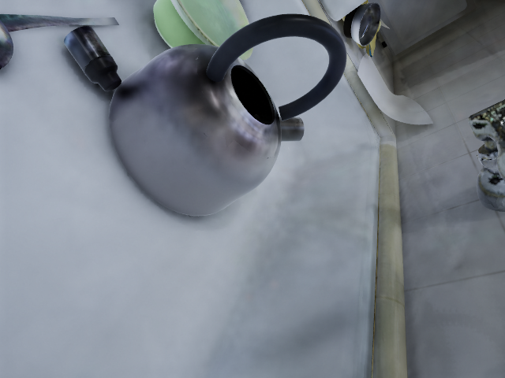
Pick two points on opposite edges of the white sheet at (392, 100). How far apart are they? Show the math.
Real span ≈ 14.5 cm
Edges: (359, 66), (416, 124)
Span in pixels = √((416 − 359)² + (124 − 66)²) = 81 px
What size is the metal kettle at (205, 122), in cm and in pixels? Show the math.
Real span ≈ 23.7 cm
Edges: (131, 176), (335, 28)
Span in pixels = √((335 − 131)² + (176 − 28)²) = 252 px
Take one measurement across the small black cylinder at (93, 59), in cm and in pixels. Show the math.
Real span ≈ 3.2 cm
Edges: (81, 68), (107, 50)
Span in pixels = √((107 − 81)² + (68 − 50)²) = 32 px
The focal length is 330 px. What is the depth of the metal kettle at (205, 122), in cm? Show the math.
Depth = focal length × real span / span in pixels = 330 × 23.7 / 252 = 31.0 cm
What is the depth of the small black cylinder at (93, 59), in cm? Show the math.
Depth = focal length × real span / span in pixels = 330 × 3.2 / 32 = 33.0 cm
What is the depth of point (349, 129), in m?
0.609
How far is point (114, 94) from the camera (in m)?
0.358
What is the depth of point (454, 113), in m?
0.566
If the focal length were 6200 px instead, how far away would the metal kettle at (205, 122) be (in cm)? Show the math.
Depth = focal length × real span / span in pixels = 6200 × 23.7 / 252 = 583.1 cm
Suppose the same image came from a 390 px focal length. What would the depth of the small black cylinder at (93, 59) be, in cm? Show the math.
Depth = focal length × real span / span in pixels = 390 × 3.2 / 32 = 39.0 cm
